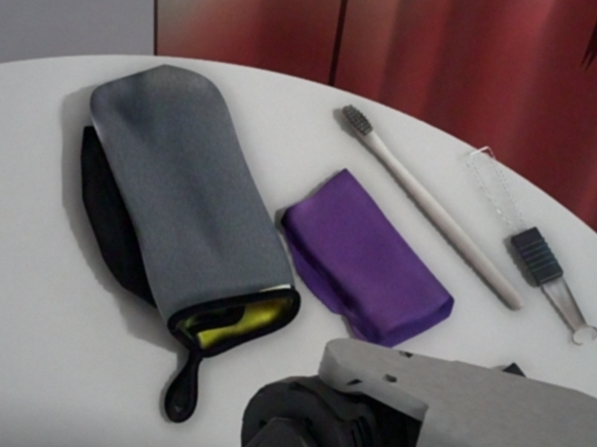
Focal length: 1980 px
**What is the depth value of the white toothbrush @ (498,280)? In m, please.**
Roughly 1.19 metres from the viewpoint.

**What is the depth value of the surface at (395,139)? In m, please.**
Roughly 1.23 metres from the viewpoint.

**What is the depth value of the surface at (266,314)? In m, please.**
Roughly 1.17 metres from the viewpoint.

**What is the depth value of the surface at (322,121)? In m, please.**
Roughly 1.23 metres from the viewpoint.

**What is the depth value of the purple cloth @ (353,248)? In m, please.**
Roughly 1.18 metres from the viewpoint.

